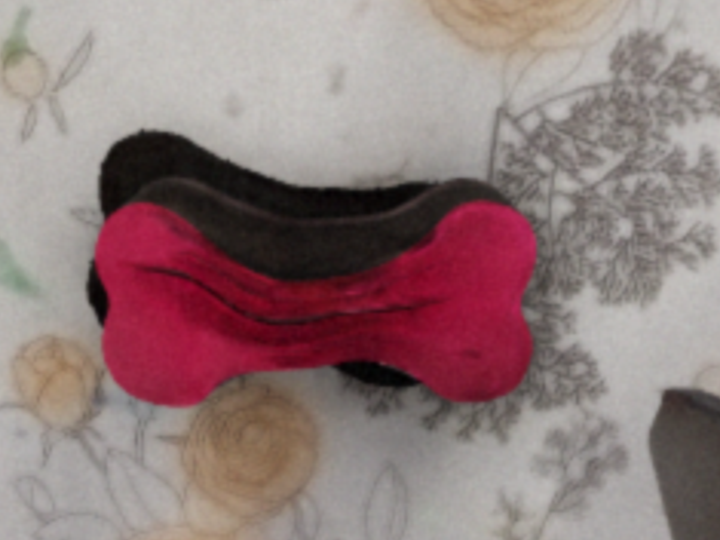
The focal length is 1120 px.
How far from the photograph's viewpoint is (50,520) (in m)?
0.220

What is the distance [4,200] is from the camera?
20.2cm

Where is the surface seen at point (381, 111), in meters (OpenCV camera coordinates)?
(0.003, -0.027, 0.201)

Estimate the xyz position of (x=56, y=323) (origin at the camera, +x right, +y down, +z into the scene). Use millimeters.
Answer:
(-58, 10, 209)

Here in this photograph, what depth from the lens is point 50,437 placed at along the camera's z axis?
0.706ft

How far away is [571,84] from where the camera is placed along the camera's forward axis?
0.202 metres

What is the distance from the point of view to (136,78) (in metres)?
0.197

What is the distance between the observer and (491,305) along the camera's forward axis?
189mm

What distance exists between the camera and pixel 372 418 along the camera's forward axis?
0.217 m

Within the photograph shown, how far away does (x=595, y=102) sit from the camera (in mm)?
203

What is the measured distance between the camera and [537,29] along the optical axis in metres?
0.199

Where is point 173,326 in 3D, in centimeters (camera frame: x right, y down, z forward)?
(-3.2, 1.0, 18.7)
